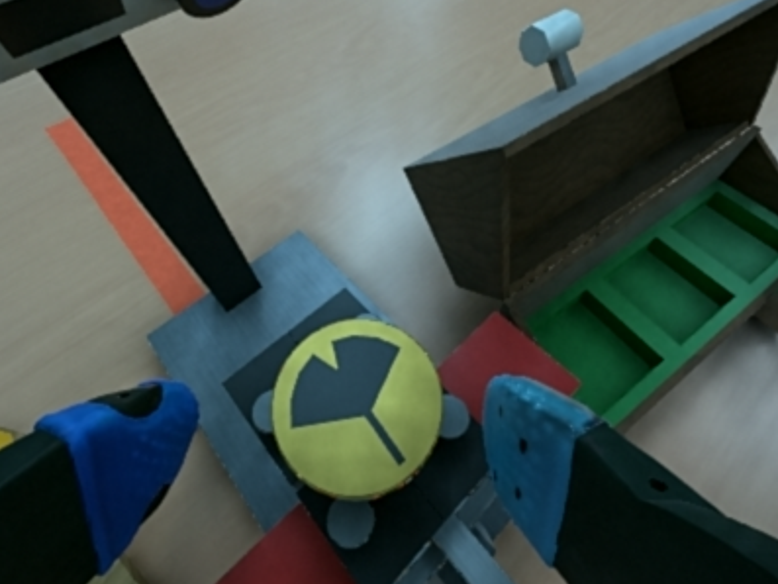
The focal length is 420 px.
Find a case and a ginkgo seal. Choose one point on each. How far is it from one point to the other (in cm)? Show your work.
Case: at (714, 251), depth: about 23.1 cm
Ginkgo seal: at (357, 385), depth: about 10.0 cm
Gap in the image plane: about 19.1 cm
Depth gap = 23.1 - 10.0 = 13.1 cm
Straight-line distance = sqrt(gap in the image plane^2 + depth gap^2) = sqrt(19.1^2 + 13.1^2) = 23.2 cm
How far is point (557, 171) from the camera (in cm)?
21.4
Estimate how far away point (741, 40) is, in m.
0.204
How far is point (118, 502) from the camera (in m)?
0.076
